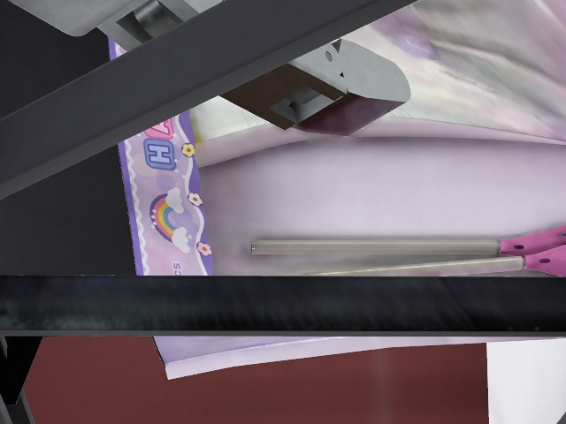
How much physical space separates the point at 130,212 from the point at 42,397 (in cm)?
85.1

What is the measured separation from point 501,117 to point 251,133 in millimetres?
141

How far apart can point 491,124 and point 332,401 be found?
0.83 meters

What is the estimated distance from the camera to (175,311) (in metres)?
1.09

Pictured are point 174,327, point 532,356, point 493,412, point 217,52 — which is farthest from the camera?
point 493,412

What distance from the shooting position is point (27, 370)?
1.26 meters

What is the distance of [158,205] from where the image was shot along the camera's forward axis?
1.23 meters

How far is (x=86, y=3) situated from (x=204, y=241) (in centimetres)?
39.4

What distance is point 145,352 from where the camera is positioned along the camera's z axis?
6.769 feet

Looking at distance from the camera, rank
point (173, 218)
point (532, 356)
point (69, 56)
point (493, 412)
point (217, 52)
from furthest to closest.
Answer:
point (493, 412), point (532, 356), point (69, 56), point (173, 218), point (217, 52)

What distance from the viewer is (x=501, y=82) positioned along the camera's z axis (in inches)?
49.76

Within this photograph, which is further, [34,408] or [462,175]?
[34,408]

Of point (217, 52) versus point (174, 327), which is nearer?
point (217, 52)

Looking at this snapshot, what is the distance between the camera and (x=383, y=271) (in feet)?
4.16

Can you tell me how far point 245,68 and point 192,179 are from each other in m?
0.49

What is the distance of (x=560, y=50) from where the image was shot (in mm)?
1266

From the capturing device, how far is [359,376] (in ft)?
6.78

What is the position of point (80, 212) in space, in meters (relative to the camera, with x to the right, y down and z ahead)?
(-0.117, 0.000, 1.286)

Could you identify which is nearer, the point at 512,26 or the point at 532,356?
the point at 512,26

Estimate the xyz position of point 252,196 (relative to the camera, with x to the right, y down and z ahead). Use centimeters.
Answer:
(-1.8, -0.9, 128.7)

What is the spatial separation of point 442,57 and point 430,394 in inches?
33.25

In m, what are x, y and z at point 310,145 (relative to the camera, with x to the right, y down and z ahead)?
(0.016, -0.039, 1.297)

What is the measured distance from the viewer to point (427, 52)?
4.137 ft
